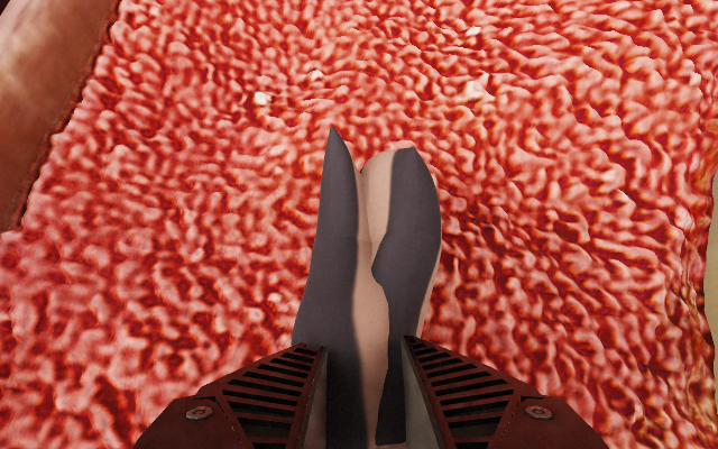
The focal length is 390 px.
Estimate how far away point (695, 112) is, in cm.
22.3
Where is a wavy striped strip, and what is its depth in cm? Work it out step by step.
Pixel: (394, 259)
Endpoints: (306, 283), (428, 304)
Span in pixels = sqrt((428 - 306)^2 + (304 - 283)^2) = 124 px
True span ≈ 4.5 cm
Distance from the camera = focal length * true span / span in pixels = 390 * 4.5 / 124 = 14.2 cm
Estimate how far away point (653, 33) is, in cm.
23.2
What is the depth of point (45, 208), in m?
0.212
